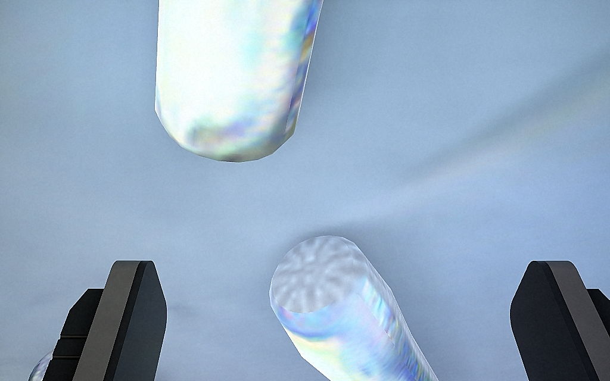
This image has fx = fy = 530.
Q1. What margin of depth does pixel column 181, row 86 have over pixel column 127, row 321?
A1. 4.7 centimetres

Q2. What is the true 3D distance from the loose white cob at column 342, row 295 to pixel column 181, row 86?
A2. 10.7 centimetres

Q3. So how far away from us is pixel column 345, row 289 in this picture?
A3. 20.8 centimetres

